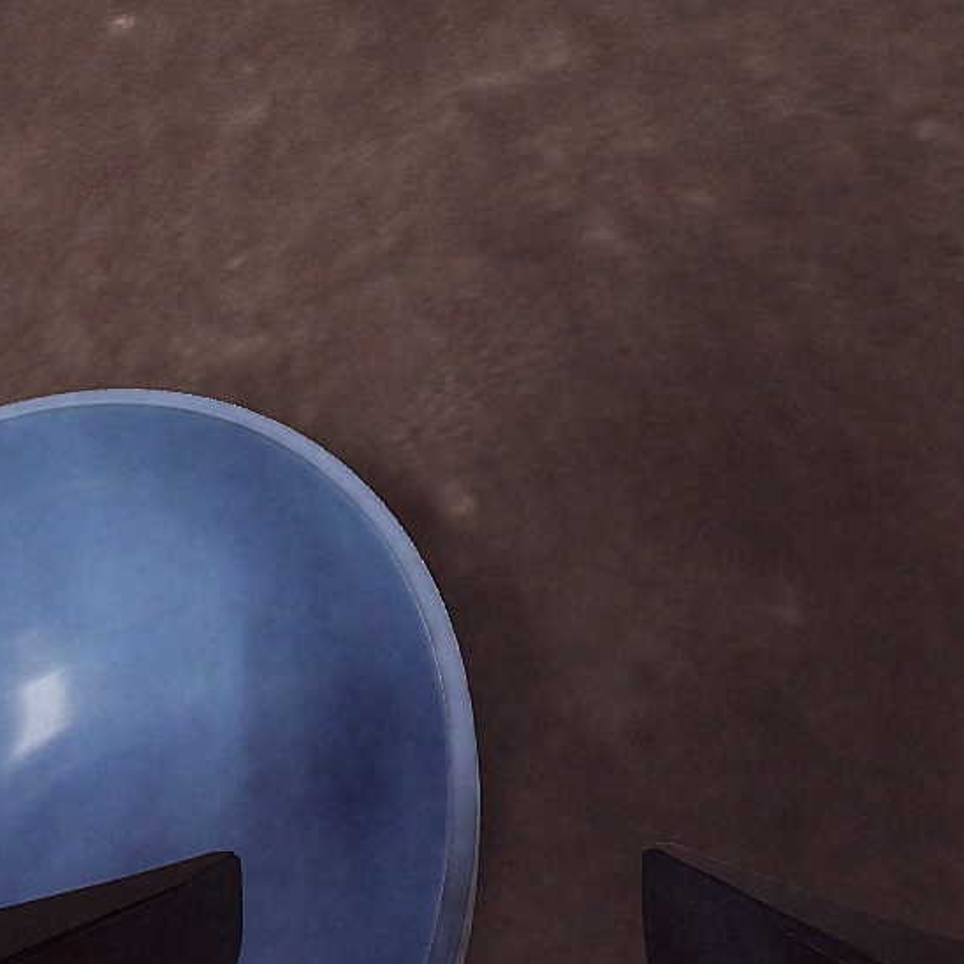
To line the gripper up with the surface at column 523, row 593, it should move 1.3 centimeters to the right and 2.1 centimeters up.
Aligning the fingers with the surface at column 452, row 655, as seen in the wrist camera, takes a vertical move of 2.0 centimeters up.
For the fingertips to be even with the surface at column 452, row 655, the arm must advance 2.8 centimeters.
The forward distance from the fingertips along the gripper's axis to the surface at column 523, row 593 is 9.6 centimeters.
